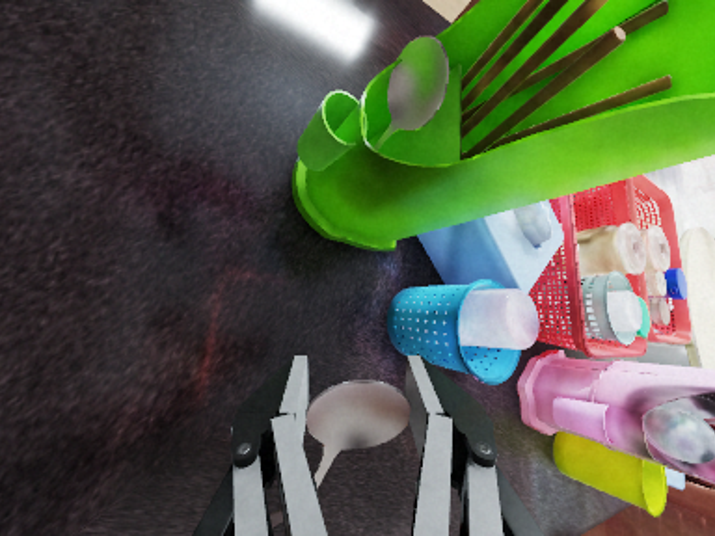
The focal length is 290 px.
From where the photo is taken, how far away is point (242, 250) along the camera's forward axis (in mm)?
257

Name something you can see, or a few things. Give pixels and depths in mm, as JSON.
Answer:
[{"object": "chopstick", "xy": [552, 47], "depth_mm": 141}, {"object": "spoons", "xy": [689, 432], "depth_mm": 313}, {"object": "spoon", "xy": [386, 412], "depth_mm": 147}, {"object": "pink caddy", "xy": [563, 397], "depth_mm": 402}]

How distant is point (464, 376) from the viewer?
38.6 centimetres

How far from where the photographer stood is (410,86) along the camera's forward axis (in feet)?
0.678

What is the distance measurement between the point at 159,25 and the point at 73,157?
0.141m

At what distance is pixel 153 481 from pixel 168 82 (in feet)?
1.034

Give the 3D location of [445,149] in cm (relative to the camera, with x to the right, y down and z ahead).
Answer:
(6.1, -8.2, 20.7)

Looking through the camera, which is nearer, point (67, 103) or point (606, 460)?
point (67, 103)

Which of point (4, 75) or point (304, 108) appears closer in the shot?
point (4, 75)

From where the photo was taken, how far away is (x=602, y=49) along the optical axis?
0.392 feet

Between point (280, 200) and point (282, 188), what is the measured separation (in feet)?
0.039

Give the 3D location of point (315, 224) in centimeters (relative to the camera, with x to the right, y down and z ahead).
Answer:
(-4.3, -4.3, 28.5)

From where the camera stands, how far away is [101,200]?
0.207 metres

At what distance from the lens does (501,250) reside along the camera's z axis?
0.308 m

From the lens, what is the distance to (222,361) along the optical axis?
236mm

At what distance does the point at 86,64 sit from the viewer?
0.213 meters

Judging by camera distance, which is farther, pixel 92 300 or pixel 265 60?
pixel 265 60

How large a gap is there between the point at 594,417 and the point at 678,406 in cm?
8.6
